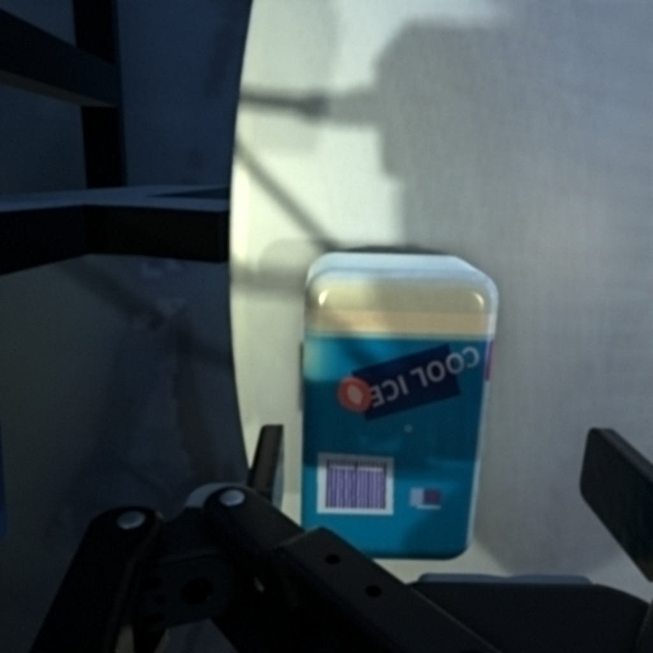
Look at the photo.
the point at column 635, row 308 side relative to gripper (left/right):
right
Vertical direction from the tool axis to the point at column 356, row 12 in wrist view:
up
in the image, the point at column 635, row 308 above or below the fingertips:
above
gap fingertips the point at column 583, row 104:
12.1 centimetres
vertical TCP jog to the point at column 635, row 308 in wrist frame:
up by 3.0 centimetres
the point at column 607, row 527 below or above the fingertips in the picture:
below
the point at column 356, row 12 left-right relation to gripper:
left
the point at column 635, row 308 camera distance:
20.3 centimetres
